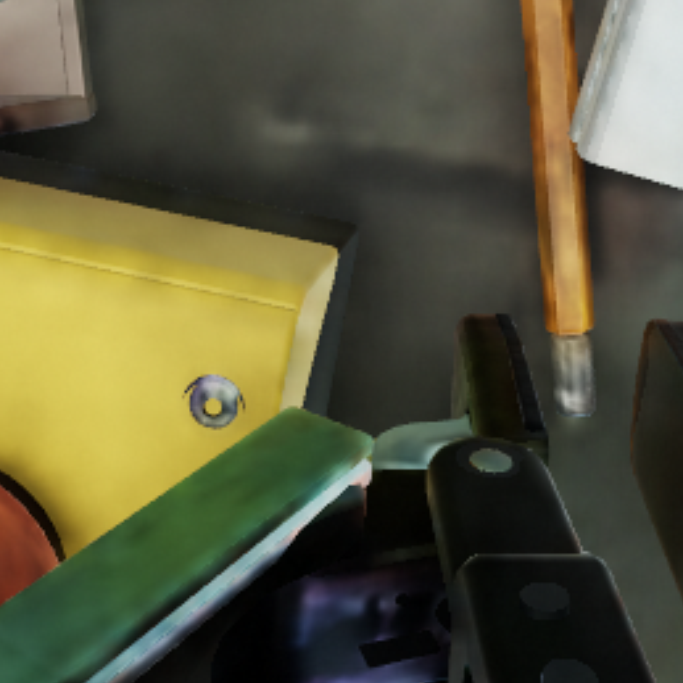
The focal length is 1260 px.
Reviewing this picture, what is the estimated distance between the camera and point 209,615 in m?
0.10

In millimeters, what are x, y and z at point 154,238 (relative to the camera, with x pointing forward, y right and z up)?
(156, -23, 13)

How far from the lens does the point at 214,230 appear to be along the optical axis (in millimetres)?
167

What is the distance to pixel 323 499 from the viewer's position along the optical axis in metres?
0.12

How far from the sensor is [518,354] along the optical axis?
152 mm

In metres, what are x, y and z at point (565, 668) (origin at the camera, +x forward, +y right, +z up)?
(0.089, 0.016, -0.023)

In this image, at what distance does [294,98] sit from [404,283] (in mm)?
33

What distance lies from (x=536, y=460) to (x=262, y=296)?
3.8cm

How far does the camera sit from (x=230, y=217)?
178 mm

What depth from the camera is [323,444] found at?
0.12 meters

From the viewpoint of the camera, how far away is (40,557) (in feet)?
0.46

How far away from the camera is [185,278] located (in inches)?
5.73

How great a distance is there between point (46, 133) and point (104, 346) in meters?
0.07

